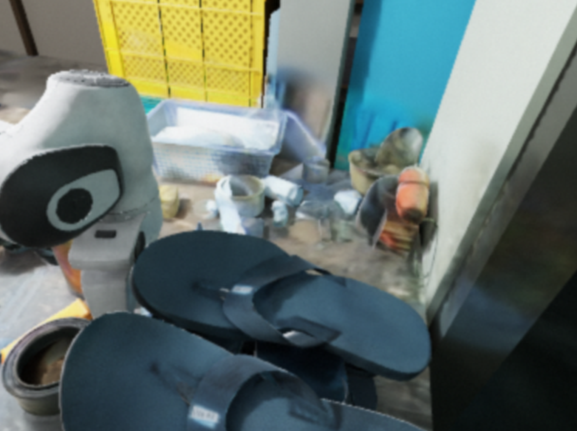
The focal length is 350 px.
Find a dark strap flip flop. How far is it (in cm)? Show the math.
Position in the image: (180, 275)
Edge pixels: (134, 261), (429, 334)
Span in the image = sqrt((429 - 134)**2 + (334 - 261)**2) = 304 px
True span ~ 28.3 cm
Depth = focal length * true span / span in the image = 350 * 28.3 / 304 = 32.6 cm
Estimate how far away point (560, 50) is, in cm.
35.0
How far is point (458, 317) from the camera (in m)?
0.51
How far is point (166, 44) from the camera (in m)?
0.96
